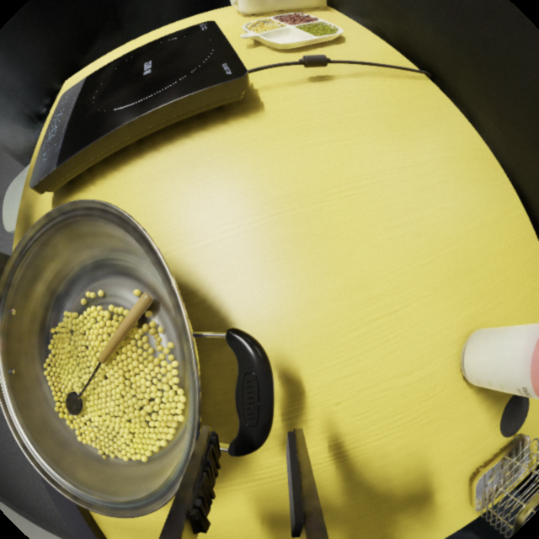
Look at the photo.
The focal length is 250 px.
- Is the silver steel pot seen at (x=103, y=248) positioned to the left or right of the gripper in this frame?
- left
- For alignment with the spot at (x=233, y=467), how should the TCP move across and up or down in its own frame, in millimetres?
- left 26 millimetres / down 119 millimetres
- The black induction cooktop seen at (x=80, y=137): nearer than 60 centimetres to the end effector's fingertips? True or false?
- true
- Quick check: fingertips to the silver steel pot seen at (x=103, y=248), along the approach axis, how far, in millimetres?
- 140 millimetres
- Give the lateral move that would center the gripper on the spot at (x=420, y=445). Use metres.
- right 0.157 metres
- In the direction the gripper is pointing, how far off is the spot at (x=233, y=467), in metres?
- 0.065 metres
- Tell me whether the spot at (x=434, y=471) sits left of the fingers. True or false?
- false
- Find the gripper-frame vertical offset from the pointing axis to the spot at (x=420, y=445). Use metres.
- down 0.102 metres
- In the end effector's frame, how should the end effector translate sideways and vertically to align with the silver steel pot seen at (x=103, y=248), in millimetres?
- left 168 millimetres / up 82 millimetres
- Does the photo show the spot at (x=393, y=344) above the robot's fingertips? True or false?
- true
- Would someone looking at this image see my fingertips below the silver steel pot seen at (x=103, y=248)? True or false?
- true
